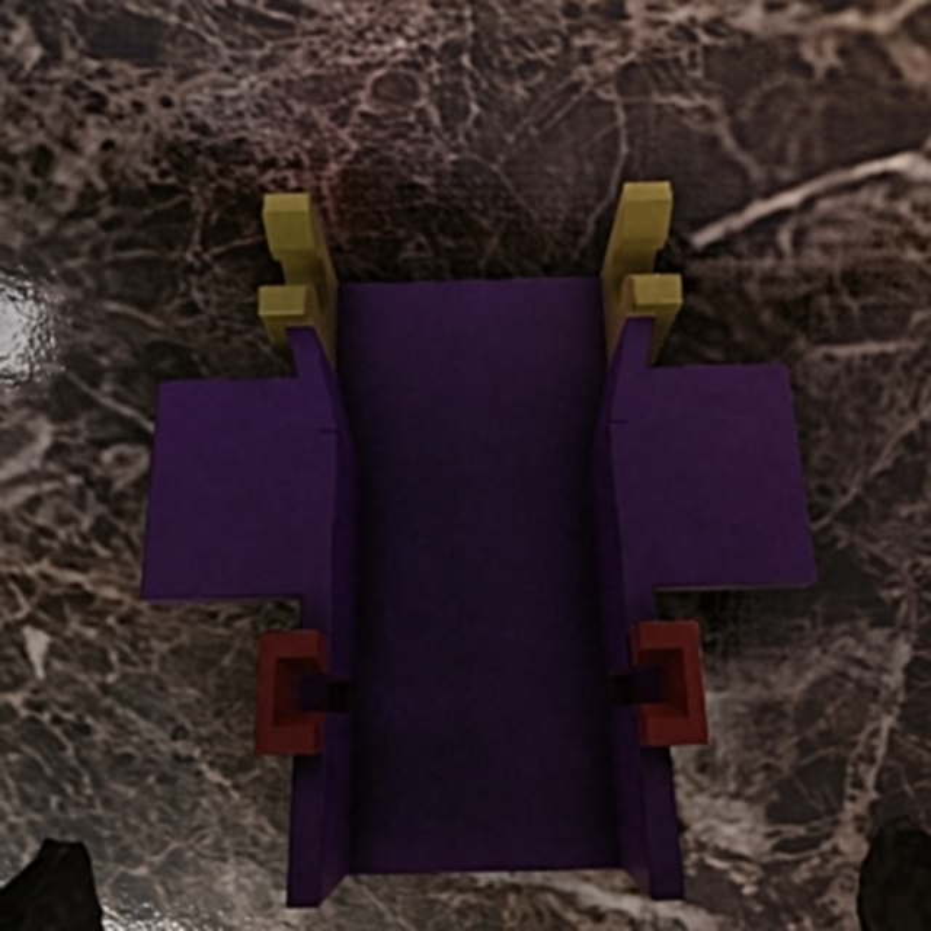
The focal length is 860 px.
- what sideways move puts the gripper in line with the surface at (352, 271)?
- 2.1 centimetres left
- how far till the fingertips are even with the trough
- 5.1 centimetres
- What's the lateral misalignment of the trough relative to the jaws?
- 1.1 centimetres right
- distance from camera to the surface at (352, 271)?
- 15.1 centimetres
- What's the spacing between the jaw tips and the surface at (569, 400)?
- 7.2 centimetres
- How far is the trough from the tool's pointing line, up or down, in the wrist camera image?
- 1.7 centimetres up
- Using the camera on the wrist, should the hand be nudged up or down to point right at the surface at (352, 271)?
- Up
